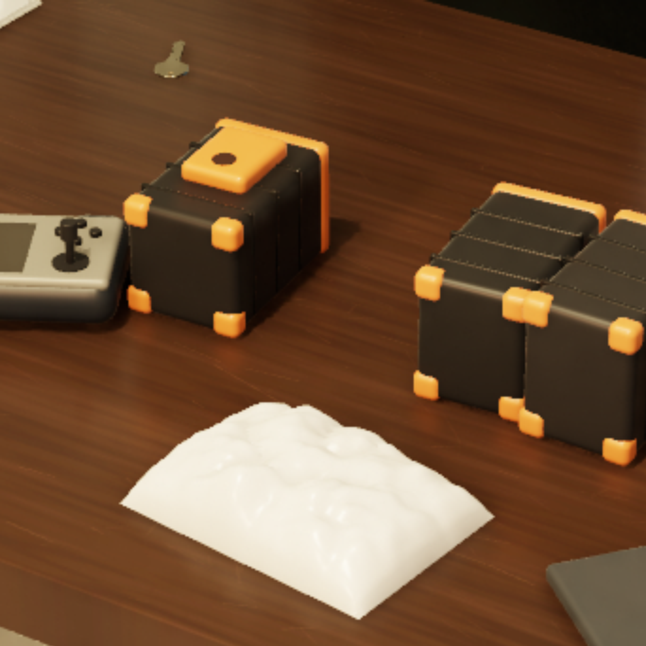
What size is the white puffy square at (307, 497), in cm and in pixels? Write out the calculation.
Actual span ≈ 16.4 cm
Edges: (188, 440), (436, 560)
Span in the image = √((436 − 188)² + (560 − 440)²) = 276 px
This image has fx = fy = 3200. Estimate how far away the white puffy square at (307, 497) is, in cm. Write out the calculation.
Distance from the camera = focal length × actual span / span in the image = 3200 × 16.4 / 276 = 190.1 cm
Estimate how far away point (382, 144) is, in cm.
219.4
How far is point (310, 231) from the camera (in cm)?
203.8
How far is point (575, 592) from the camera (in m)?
1.75
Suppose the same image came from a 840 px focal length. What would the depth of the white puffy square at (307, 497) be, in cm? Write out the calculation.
Distance from the camera = focal length × actual span / span in the image = 840 × 16.4 / 276 = 49.9 cm
